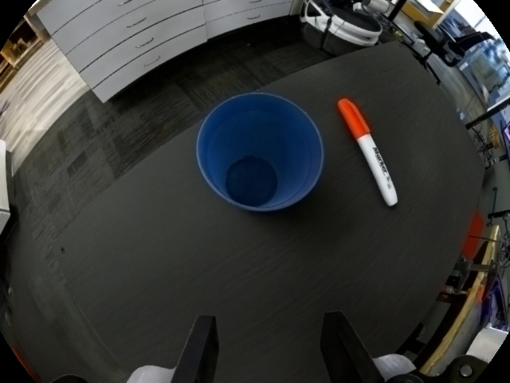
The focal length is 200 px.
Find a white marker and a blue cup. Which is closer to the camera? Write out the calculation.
White marker: at (390, 199), depth ≈ 18.8 cm
Blue cup: at (285, 150), depth ≈ 16.0 cm
Depths: 16.0 < 18.8
Answer: blue cup
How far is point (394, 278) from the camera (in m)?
0.183
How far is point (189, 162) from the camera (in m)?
0.188
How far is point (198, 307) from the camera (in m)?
0.161
